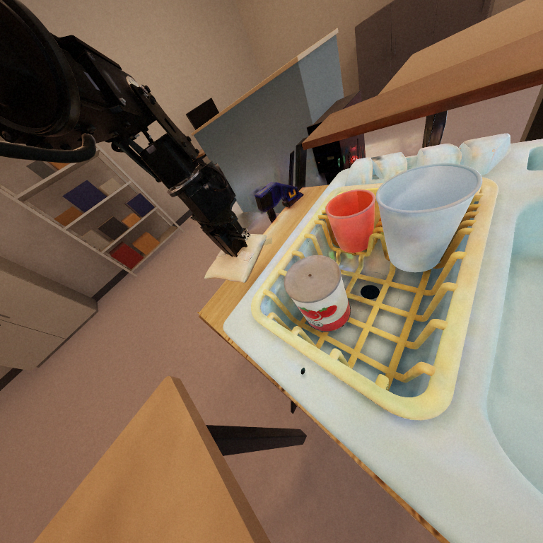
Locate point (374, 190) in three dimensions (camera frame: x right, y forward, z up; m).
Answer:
(0.107, 0.183, 0.084)

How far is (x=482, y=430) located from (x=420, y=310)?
96 millimetres

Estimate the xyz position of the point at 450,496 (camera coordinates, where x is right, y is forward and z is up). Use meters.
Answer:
(0.066, 0.065, -0.083)

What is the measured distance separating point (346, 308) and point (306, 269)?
51 millimetres

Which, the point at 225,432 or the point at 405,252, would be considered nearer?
the point at 405,252

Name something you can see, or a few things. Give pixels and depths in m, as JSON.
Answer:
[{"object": "beige cloth pouch", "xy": [230, 268], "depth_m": 0.233}, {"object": "tomato can", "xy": [308, 283], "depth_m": 0.135}, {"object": "red cup", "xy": [343, 219], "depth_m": 0.158}, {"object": "light blue cup", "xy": [438, 209], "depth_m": 0.098}, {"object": "yellow dish rack", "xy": [449, 339], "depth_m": 0.087}]

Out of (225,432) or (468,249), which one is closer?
(468,249)

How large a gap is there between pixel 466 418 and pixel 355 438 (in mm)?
47

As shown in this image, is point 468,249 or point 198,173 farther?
point 198,173

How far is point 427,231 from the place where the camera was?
0.368ft

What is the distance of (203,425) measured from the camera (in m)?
0.24

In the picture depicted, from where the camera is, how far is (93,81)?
4.22 inches

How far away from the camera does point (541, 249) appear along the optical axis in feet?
0.44

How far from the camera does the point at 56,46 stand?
76mm

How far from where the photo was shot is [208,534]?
161 millimetres

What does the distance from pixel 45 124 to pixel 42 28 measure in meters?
0.04

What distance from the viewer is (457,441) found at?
2.81 inches

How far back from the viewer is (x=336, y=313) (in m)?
0.14
